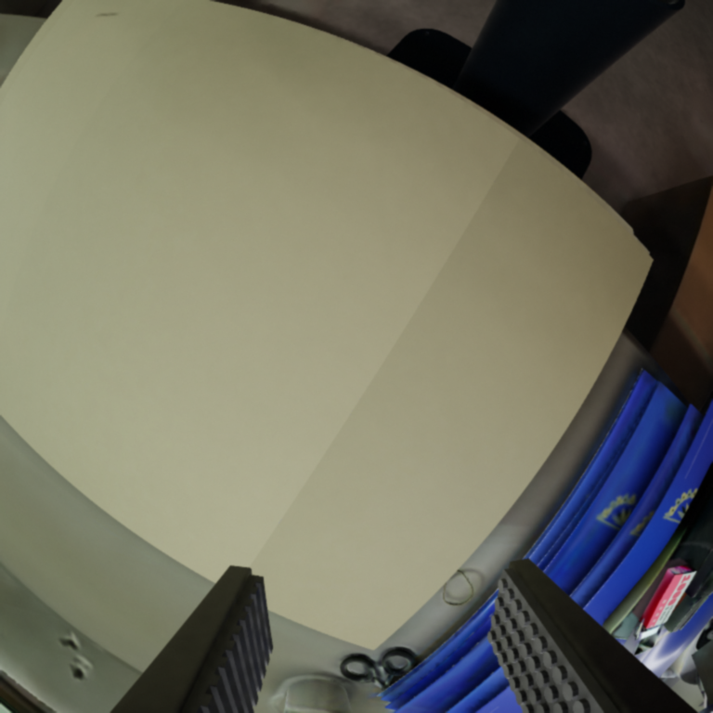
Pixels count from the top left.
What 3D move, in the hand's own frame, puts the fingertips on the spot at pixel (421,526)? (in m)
The hand-frame displacement from the fingertips to the spot at pixel (421,526) is 0.039 m to the right, 0.062 m down and 0.168 m forward.
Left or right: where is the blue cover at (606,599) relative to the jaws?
Right, as far as I can tell.
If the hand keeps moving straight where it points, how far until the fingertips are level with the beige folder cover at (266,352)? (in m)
0.150 m or so.
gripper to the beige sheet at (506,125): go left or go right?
Right, I think.
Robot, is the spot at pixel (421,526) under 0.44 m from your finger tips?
yes
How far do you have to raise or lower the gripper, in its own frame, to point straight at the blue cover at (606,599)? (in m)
For the arm to point straight at the blue cover at (606,599), its up/down shift in the gripper's frame is 0.127 m down.
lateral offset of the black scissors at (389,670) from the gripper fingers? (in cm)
2.7 cm to the right.
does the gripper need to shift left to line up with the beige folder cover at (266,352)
yes
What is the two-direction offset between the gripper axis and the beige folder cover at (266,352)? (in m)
Shift 0.059 m to the left and 0.059 m up.
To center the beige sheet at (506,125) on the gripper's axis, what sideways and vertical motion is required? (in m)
Aligning the claw with the beige sheet at (506,125) in the gripper's own frame takes 0.094 m to the right and 0.208 m up.
